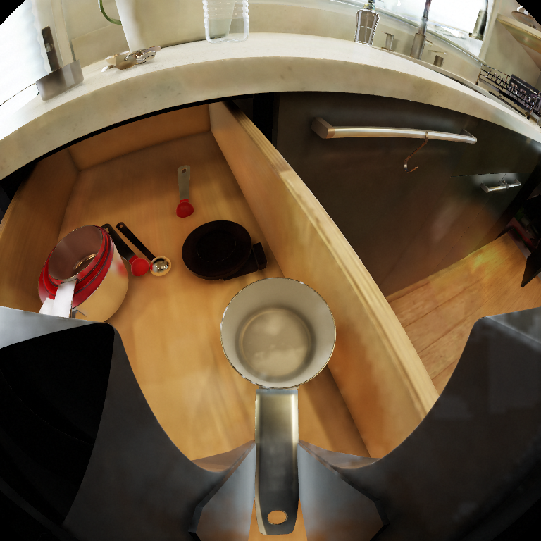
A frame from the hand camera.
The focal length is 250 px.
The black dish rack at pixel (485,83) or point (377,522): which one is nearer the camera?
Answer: Point (377,522).
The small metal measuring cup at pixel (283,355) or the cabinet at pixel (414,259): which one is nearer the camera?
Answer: The small metal measuring cup.
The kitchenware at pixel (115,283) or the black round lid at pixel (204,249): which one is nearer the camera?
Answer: The kitchenware.
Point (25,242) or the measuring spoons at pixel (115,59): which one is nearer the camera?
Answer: Point (25,242).
